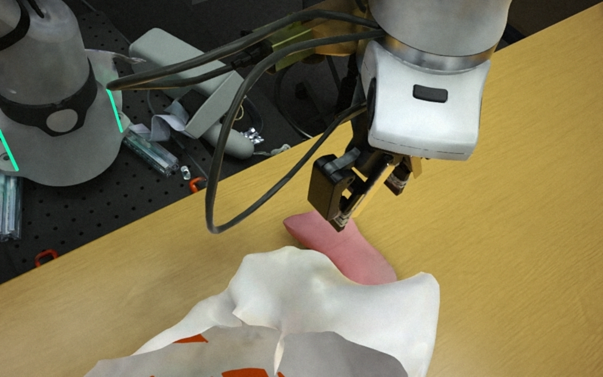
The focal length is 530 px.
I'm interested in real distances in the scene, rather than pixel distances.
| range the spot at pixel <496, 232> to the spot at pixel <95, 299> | 0.463 m. |
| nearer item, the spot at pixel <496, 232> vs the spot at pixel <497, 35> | The spot at pixel <497, 35>. |
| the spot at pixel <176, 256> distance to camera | 0.576 m. |
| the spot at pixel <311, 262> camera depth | 0.398 m. |
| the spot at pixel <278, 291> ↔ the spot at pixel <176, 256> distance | 0.209 m. |
